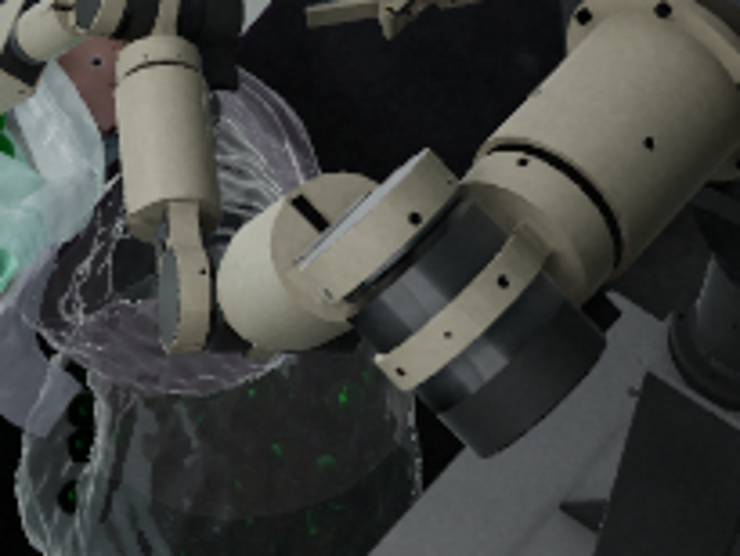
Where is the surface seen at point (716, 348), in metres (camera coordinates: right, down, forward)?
(0.274, 0.056, 2.230)

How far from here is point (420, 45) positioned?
336.5 centimetres

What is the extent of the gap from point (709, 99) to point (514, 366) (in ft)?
0.762

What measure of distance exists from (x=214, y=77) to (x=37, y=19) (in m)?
0.149

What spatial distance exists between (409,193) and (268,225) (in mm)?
151

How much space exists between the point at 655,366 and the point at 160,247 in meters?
0.482

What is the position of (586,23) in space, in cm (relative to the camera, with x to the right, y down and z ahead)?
(14.0, -16.6, 181.7)

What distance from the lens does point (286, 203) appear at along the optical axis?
69.59 inches

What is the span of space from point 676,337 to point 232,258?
0.526 meters

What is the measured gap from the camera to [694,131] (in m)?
1.751

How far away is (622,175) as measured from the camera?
1.713 meters

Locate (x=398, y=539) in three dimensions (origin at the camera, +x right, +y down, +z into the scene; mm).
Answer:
(27, 247, 2625)

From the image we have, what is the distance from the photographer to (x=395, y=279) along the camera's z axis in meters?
1.661

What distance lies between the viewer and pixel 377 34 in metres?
3.370

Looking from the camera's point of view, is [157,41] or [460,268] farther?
[157,41]

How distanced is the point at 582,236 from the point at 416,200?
113 millimetres

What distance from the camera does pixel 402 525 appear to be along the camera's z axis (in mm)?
2634

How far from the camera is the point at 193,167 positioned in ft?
6.510

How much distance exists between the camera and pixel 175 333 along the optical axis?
6.372ft
